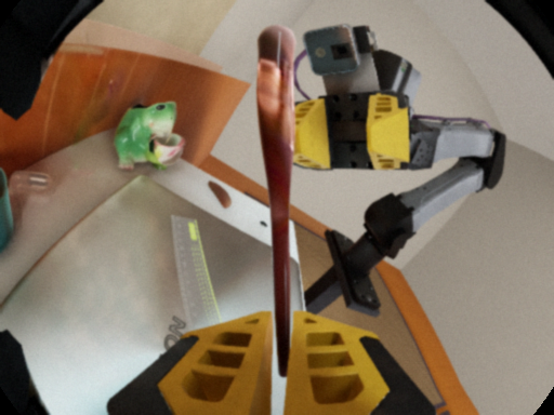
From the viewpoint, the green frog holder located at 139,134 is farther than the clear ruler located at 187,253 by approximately 6.3 cm.
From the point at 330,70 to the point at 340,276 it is 33.0 cm.
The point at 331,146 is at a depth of 19.2 cm.
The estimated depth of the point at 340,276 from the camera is 38.3 cm.
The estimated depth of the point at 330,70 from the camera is 16.5 cm.
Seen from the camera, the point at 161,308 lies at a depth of 14.3 cm.
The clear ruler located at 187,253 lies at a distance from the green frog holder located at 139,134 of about 19.0 cm.
